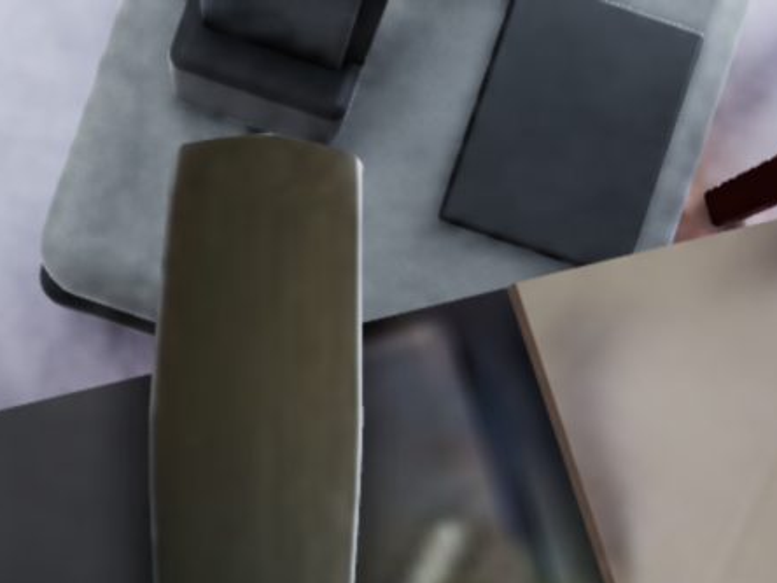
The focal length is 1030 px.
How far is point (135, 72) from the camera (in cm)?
77.7
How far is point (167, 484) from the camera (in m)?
0.122
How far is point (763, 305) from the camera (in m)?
0.128
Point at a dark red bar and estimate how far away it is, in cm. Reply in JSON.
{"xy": [749, 188], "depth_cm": 90.0}
